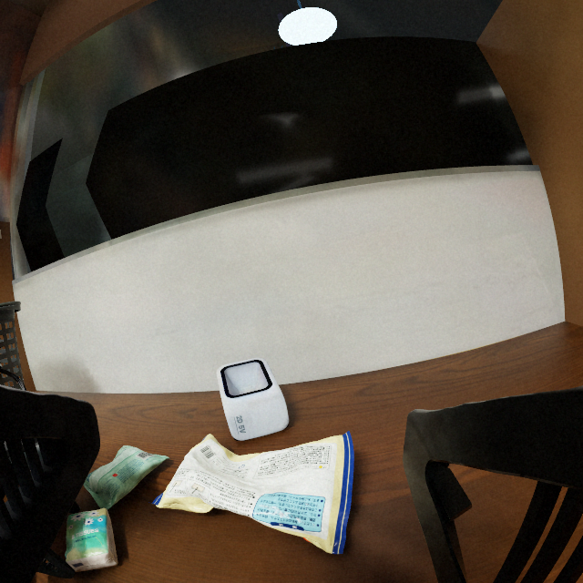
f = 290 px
**Question:** What's the camera's distance to the white barcode scanner at pixel <242, 381>?
**Answer:** Around 470 mm.

**Question:** Along the viewing direction, how far away is the point at <139, 554>?
**Answer:** Around 169 mm.

**Question:** does the point at <391, 471> exceed 200 mm in distance from the camera
Return a boolean.
**Answer:** True

**Question:** What distance separates the point at <332, 532> from the camera?
**Answer:** Around 180 mm.

**Question:** I need to know: is the point at <389, 494> over 96 mm from the camera? Return a boolean.
**Answer:** True

**Question:** For this image, determine the depth of the point at <577, 203>.
**Answer:** Around 387 mm.

